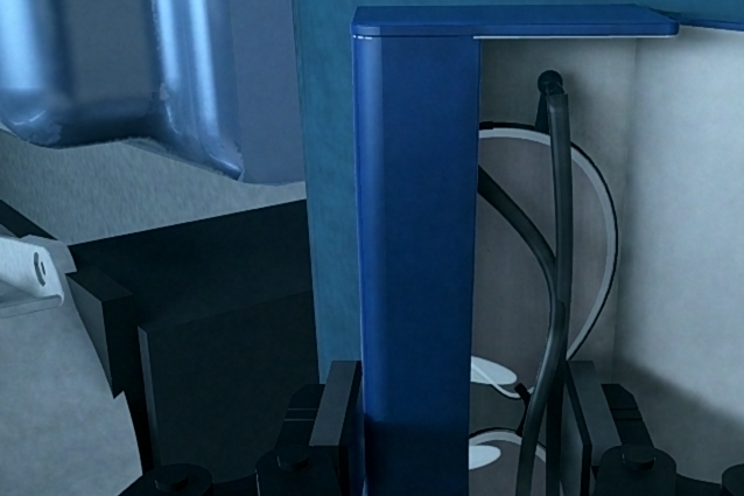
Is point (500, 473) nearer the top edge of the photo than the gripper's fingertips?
No.
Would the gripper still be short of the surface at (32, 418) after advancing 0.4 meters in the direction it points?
No
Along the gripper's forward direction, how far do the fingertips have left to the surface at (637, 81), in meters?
0.010 meters or so.
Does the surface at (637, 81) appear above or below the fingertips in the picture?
The surface at (637, 81) appears above the fingertips in the picture.
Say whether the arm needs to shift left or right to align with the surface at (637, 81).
Right for the surface at (637, 81).
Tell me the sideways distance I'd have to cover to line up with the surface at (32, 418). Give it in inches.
7.3 inches to the left, more or less.
